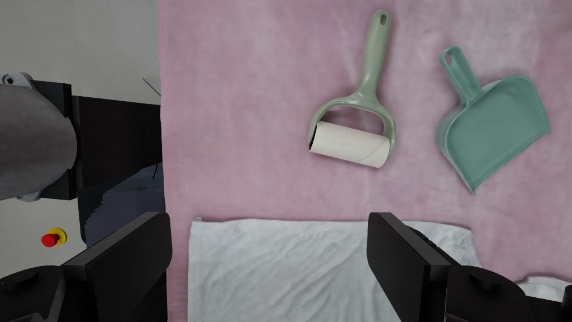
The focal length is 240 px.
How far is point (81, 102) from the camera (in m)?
0.354
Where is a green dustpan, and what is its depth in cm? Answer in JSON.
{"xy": [496, 122], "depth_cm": 34.7}
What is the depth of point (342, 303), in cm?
39.8
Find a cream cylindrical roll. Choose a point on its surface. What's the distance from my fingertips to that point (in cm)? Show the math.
Where the fingertips would meet: pixel (269, 232), depth ≈ 9.7 cm
Cream cylindrical roll: pixel (344, 143), depth ≈ 31.2 cm
Ahead = object depth - fingertip depth = 31.2 - 9.7 = 21.5 cm
Right of the fingertips ≈ 8.3 cm
Down from the fingertips ≈ -5.1 cm
Distance = √(ahead² + right² + down²) = √(21.5² + 8.3² + (-5.1)²) = 23.6 cm
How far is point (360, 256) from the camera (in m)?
0.383
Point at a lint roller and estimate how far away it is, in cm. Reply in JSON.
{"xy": [369, 100], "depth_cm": 30.5}
